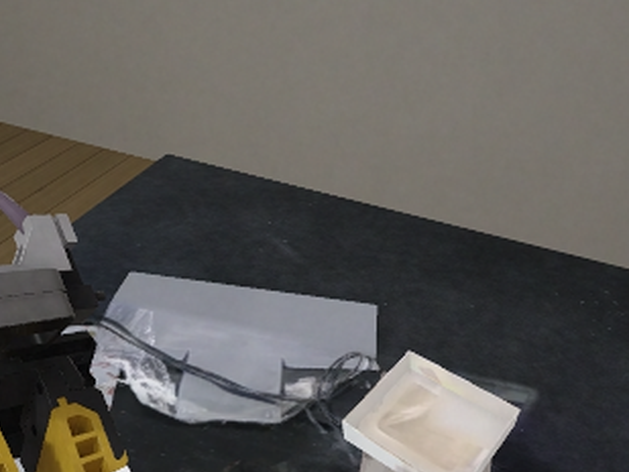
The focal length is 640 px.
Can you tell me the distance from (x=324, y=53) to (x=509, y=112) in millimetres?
608

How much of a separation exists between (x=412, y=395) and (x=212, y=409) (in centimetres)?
21.2

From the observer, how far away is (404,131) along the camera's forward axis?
83.64 inches

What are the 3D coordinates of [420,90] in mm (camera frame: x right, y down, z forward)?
(340, -444, 2041)

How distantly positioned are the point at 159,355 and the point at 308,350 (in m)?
0.151

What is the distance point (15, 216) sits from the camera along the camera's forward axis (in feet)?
1.012

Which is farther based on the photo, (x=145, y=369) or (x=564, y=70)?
(x=564, y=70)

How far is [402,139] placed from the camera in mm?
2140

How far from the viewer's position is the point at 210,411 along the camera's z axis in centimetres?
60.4

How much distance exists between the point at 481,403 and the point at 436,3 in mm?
1642

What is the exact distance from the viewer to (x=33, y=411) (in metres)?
0.324

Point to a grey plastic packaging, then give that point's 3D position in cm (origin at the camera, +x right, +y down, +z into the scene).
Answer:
[216,320], at (-10.5, 9.6, 71.6)

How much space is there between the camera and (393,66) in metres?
2.038

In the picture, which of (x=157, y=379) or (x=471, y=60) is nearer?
(x=157, y=379)

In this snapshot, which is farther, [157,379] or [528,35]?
[528,35]

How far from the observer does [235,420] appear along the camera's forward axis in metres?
0.596

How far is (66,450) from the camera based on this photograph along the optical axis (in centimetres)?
30.2

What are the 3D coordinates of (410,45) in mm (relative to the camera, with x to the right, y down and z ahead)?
(299, -561, 1990)
